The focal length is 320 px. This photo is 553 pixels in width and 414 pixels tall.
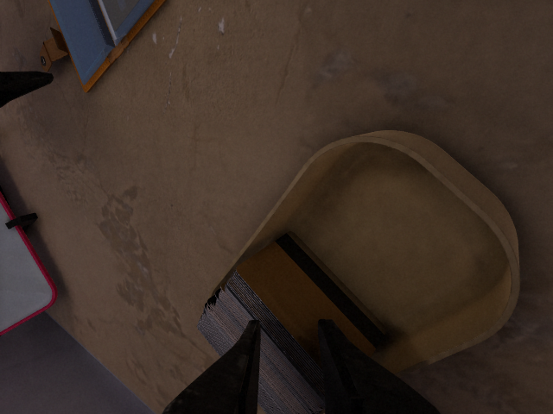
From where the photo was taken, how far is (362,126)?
0.574 feet

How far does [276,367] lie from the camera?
181 mm

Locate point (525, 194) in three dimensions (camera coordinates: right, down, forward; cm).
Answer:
(10.9, -0.5, 14.2)

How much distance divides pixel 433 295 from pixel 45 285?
1.846 feet

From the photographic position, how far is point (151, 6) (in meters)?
0.238

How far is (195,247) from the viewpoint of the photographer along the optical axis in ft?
0.963

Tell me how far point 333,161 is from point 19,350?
2.393 ft

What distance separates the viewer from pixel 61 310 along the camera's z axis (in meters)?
0.578

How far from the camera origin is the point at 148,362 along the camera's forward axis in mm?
423

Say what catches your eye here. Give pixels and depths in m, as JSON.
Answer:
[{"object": "card holder", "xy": [78, 38], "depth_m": 0.288}, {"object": "beige oval container", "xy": [402, 245], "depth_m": 0.177}]

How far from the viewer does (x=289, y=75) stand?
0.630ft

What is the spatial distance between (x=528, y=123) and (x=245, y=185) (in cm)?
16.4

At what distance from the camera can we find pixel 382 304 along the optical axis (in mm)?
194

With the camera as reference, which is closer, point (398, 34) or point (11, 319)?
point (398, 34)

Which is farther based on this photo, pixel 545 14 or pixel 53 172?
pixel 53 172

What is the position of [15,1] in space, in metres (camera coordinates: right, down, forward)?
(-0.293, -0.231, 0.363)

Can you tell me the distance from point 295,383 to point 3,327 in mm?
555

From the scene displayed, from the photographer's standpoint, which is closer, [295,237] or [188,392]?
[188,392]
